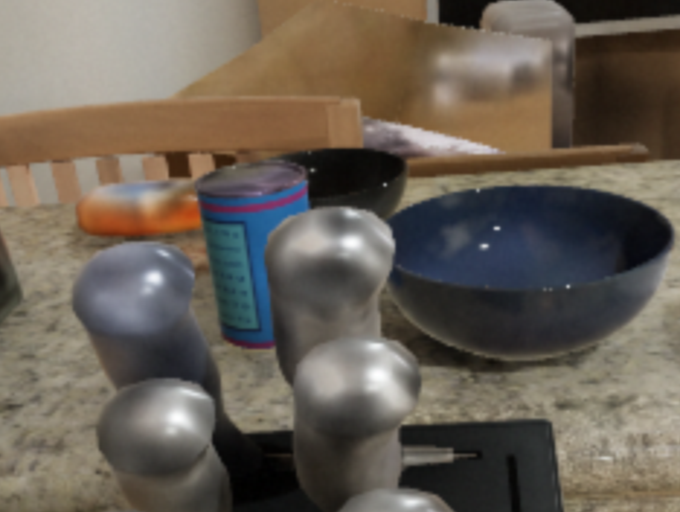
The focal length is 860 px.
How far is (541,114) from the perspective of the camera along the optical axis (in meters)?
1.406

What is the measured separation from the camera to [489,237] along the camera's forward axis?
0.638 meters

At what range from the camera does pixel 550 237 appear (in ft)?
2.061

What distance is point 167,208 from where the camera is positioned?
792 mm

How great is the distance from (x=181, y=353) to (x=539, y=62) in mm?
1280

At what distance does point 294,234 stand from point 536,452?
0.142m

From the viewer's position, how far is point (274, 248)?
0.179 metres

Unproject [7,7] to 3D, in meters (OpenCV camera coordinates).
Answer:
(-0.487, -0.360, 1.307)

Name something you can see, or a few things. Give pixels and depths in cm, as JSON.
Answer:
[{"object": "dark blue bowl", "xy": [533, 251], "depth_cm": 63.1}]

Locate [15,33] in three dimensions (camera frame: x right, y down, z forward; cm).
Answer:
(-48.4, -32.8, 132.7)

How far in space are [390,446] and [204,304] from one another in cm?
48.7

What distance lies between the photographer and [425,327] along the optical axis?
0.519 m

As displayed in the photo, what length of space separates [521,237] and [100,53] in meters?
1.254

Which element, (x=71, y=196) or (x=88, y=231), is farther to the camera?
(x=71, y=196)

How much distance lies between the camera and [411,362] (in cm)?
17.0

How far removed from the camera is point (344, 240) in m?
0.174
